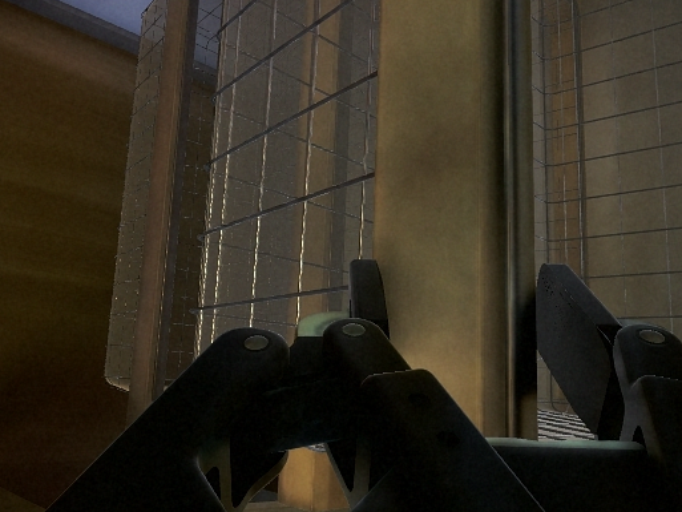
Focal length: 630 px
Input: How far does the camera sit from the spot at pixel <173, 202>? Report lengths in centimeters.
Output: roughly 59.5 cm
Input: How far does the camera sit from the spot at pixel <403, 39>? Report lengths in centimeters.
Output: roughly 17.3 cm
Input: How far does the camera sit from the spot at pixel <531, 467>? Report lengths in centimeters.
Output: roughly 8.9 cm
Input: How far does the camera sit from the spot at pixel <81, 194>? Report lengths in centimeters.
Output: roughly 100.0 cm
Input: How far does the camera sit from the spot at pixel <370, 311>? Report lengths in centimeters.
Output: roughly 13.2 cm
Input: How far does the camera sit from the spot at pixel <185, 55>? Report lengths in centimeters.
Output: roughly 62.5 cm
